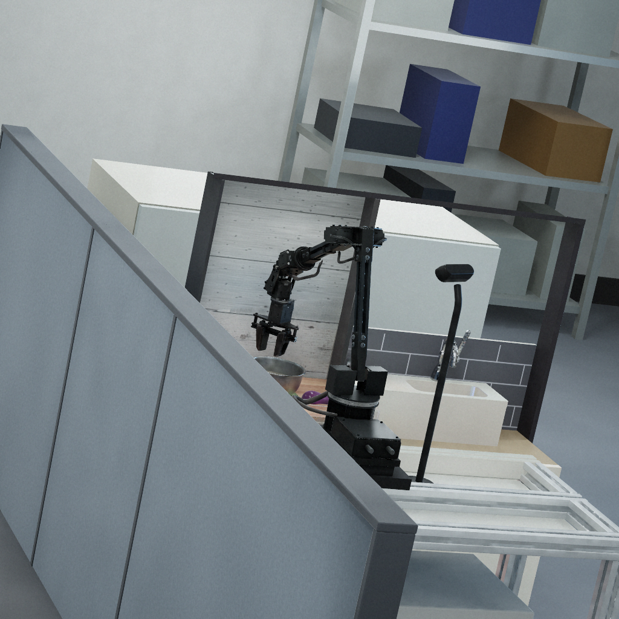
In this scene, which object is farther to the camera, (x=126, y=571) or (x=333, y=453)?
(x=126, y=571)

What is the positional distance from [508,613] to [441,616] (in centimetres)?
13.2

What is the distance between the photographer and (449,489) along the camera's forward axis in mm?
4186

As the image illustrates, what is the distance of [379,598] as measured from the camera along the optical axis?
128.18 inches

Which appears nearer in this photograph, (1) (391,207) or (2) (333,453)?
(2) (333,453)

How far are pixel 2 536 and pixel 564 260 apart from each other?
132.8cm

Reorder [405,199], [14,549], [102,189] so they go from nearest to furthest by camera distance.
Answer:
[405,199] → [14,549] → [102,189]

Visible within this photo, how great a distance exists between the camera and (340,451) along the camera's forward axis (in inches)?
137.58

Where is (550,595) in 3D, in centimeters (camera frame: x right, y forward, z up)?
(55.0, 526.7, -65.2)

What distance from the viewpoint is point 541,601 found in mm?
5220

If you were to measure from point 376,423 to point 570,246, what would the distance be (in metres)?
0.80

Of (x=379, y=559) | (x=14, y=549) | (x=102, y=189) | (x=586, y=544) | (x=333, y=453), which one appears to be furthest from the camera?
(x=102, y=189)

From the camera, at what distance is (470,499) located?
165.13 inches

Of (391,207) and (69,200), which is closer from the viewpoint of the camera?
(69,200)

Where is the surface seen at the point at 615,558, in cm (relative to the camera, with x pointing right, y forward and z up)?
(54.3, 410.9, -44.3)

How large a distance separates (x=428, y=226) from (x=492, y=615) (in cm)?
149.4

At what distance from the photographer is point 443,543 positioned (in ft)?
13.04

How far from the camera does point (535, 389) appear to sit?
483.9 centimetres

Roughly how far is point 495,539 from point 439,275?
19.69 inches

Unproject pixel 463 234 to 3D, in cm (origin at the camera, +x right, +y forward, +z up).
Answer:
(36.3, 542.9, 17.7)

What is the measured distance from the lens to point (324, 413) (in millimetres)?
4165

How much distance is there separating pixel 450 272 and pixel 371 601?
1056mm

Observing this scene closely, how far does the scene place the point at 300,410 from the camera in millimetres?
3661
